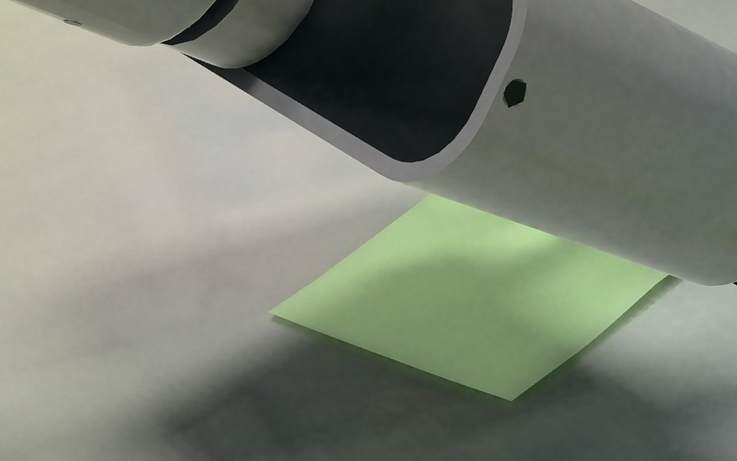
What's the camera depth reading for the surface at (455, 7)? roughly 0.501 metres
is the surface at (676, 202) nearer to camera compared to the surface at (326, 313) yes
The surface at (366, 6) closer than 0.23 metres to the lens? no
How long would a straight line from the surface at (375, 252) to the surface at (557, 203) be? roughly 0.187 metres
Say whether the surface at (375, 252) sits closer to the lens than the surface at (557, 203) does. no
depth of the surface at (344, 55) roughly 0.520 metres
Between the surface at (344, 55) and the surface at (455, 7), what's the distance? roughly 0.029 metres
